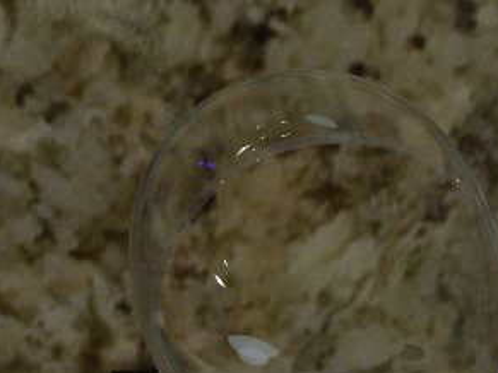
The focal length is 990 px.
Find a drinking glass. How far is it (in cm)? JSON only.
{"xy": [267, 271], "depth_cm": 27.4}
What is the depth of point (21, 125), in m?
0.270
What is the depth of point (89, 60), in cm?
26.6
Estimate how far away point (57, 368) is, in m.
0.288
